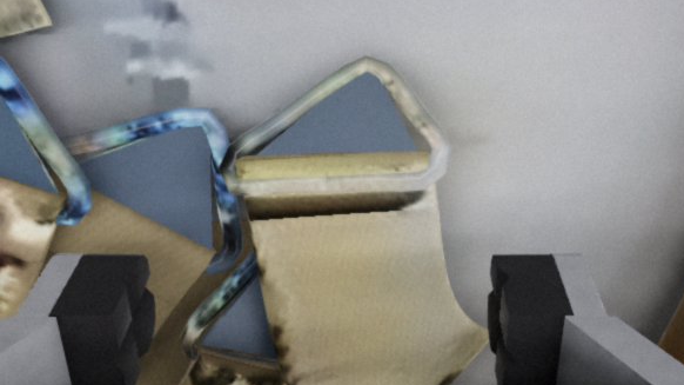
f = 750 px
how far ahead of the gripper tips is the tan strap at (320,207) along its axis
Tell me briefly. Estimated 2.5 cm.
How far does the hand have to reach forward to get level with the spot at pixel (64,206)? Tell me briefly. That'd be 2.5 cm.
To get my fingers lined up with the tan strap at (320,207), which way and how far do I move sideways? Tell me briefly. Around 0.2 cm left.
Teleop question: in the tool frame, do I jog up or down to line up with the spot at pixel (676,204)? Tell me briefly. The gripper should go down.
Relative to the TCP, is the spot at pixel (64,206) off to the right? no
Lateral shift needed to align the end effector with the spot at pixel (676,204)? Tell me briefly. Approximately 8.4 cm right.
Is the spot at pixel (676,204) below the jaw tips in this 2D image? No.
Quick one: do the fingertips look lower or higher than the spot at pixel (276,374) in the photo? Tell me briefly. The fingertips are higher in the photo.
